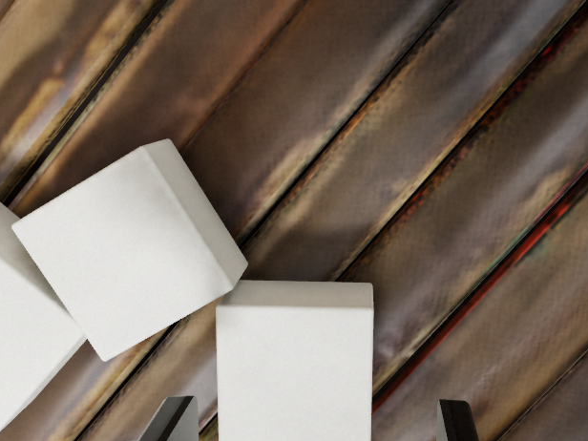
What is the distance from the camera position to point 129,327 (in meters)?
0.193

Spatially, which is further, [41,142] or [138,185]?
[41,142]

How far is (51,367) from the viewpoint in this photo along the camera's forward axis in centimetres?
19.8

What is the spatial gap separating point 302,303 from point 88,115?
88mm

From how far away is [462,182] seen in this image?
20.1cm

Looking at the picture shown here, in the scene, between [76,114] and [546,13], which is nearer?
[546,13]

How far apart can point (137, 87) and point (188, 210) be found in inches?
1.79

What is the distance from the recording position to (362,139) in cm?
20.2

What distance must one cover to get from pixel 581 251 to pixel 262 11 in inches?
4.80

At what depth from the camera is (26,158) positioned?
0.216 m

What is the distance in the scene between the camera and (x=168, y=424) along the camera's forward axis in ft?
0.471

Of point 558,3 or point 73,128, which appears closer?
point 558,3

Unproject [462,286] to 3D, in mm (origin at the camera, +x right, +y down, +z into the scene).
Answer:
(54, 21, 209)

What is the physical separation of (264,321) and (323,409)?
0.031 meters

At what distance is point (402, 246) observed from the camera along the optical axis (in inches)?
8.17

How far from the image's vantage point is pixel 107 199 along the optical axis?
0.611 feet

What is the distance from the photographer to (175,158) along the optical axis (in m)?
0.201

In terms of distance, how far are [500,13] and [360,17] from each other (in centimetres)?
4.1

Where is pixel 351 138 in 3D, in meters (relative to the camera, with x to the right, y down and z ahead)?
(0.018, -0.025, 0.203)

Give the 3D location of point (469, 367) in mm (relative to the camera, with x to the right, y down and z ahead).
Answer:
(57, 47, 212)

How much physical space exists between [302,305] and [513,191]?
0.073 meters
